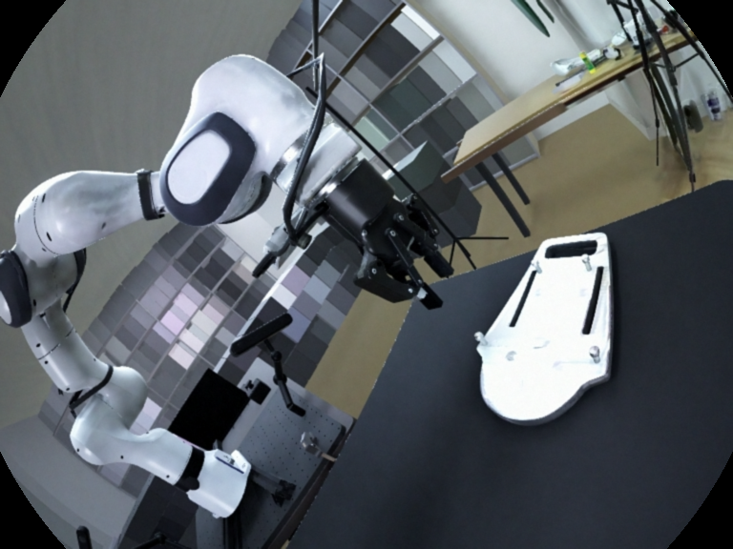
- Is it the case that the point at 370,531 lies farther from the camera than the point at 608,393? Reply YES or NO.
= YES.
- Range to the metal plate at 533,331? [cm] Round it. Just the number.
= 30
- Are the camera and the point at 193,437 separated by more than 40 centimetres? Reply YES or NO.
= YES.
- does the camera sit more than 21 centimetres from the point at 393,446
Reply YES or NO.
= YES.
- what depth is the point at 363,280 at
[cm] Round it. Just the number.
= 26
